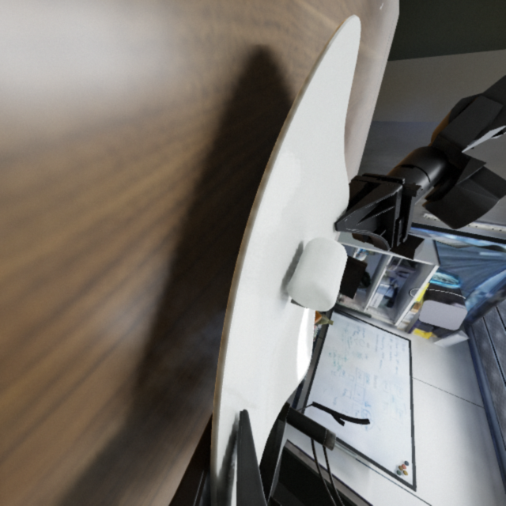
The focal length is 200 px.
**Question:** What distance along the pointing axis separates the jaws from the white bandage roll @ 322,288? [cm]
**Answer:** around 5.2 centimetres

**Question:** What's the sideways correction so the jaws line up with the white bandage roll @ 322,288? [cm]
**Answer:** right by 5.1 centimetres

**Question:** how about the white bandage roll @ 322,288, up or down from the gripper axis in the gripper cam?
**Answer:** up

